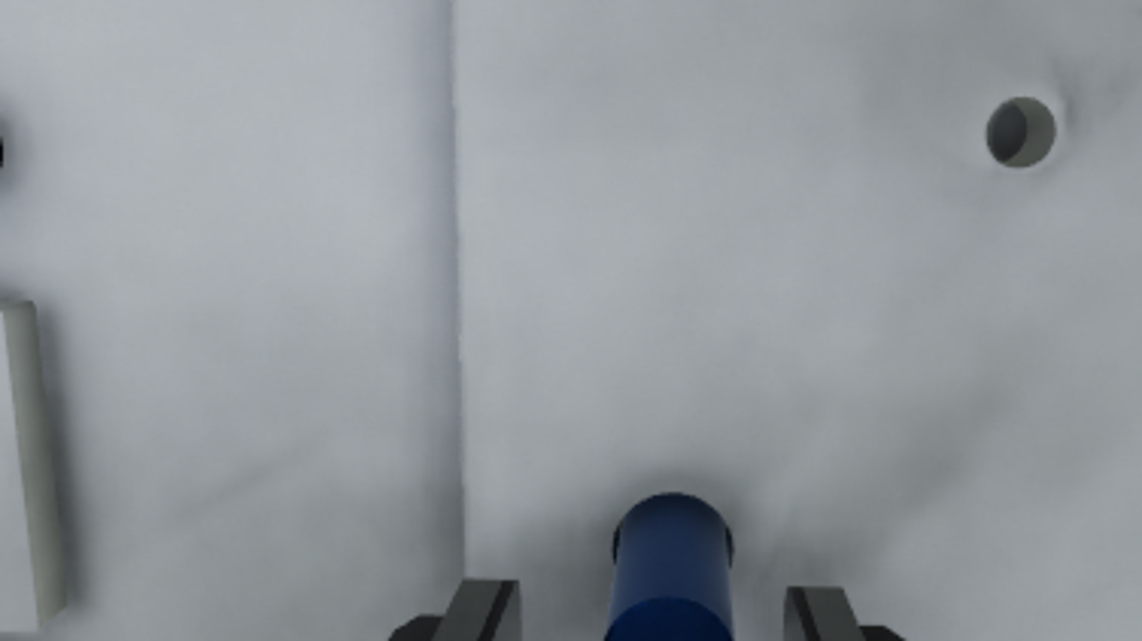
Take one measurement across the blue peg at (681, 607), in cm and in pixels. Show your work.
Physical span ≈ 1.5 cm
Endpoints: (608, 607), (731, 607)
Apparent span = 731 − 608 = 123 px
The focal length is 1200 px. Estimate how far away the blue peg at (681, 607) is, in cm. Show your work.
Distance = focal length × physical span / apparent span = 1200 × 1.5 / 123 = 14.6 cm
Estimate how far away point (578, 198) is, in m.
0.161
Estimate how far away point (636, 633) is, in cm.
13.7
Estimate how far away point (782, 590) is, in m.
0.173
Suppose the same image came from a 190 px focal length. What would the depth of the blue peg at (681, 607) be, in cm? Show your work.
Distance = focal length × physical span / apparent span = 190 × 1.5 / 123 = 2.3 cm
